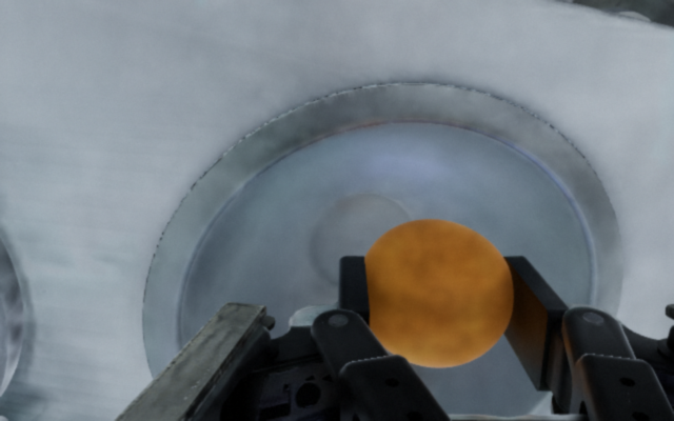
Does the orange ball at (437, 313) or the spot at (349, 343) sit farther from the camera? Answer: I think the orange ball at (437, 313).
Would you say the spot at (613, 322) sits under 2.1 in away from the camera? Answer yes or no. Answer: No.
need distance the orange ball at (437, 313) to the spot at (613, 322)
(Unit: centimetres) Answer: About 4 cm apart.
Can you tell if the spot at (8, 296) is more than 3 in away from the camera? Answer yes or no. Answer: Yes.
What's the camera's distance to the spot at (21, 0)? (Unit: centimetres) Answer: Roughly 14 cm.
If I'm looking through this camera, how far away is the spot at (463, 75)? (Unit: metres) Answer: Estimated at 0.16 m.
